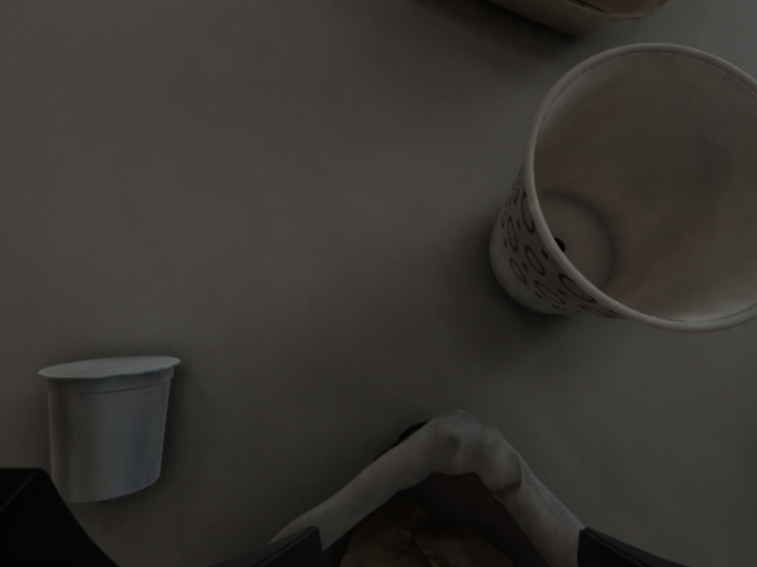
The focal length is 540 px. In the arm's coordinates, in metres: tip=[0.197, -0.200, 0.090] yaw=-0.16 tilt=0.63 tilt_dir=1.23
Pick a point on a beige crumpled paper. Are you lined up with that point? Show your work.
Beige crumpled paper: at (458, 565)
Where the gripper would land if it went straight down: (419, 478)
Gap right in the image ≈ 0.012 m
Gap up in the image ≈ -0.025 m
Image right, in the arm's axes = (cos(yaw), sin(yaw)) = (cos(-0.16), sin(-0.16)) = (0.987, -0.159)
Image up, in the arm's axes = (-sin(yaw), cos(yaw)) = (0.159, 0.987)
Move = gap right · image right + gap up · image up = 0.012 · (0.987, -0.159) + (-0.025) · (0.159, 0.987) = (0.008, -0.027) m
New position = tip + move = (0.197, -0.200) + (0.008, -0.027) = (0.205, -0.227) m
Distance to move = √(0.008² + (-0.027)²) = 0.028 m
Lined up (within 0.02 m)? 0.028 ≥ 0.02, so no
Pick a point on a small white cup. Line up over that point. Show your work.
Small white cup: at (99, 459)
Where the gripper would land if it went straight down: (419, 478)
Gap right in the image ≈ -0.118 m
Gap up in the image ≈ 0.013 m
Image right, in the arm's axes = (cos(yaw), sin(yaw)) = (cos(-0.16), sin(-0.16)) = (0.987, -0.159)
Image up, in the arm's axes = (-sin(yaw), cos(yaw)) = (0.159, 0.987)
Move = gap right · image right + gap up · image up = -0.118 · (0.987, -0.159) + 0.013 · (0.159, 0.987) = (-0.114, 0.032) m
New position = tip + move = (0.197, -0.200) + (-0.114, 0.032) = (0.083, -0.168) m
Distance to move = √((-0.114)² + 0.032²) = 0.118 m
Lined up before the move (within 0.02 m)? 0.118 ≥ 0.02, so no
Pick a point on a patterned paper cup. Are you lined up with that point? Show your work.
Patterned paper cup: at (656, 140)
Where the gripper would land if it went straight down: (419, 478)
Gap right in the image ≈ 0.090 m
Gap up in the image ≈ 0.127 m
Image right, in the arm's axes = (cos(yaw), sin(yaw)) = (cos(-0.16), sin(-0.16)) = (0.987, -0.159)
Image up, in the arm's axes = (-sin(yaw), cos(yaw)) = (0.159, 0.987)
Move = gap right · image right + gap up · image up = 0.090 · (0.987, -0.159) + 0.127 · (0.159, 0.987) = (0.109, 0.111) m
New position = tip + move = (0.197, -0.200) + (0.109, 0.111) = (0.306, -0.089) m
Distance to move = √(0.109² + 0.111²) = 0.156 m
Lined up (within 0.02 m)? 0.156 ≥ 0.02, so no
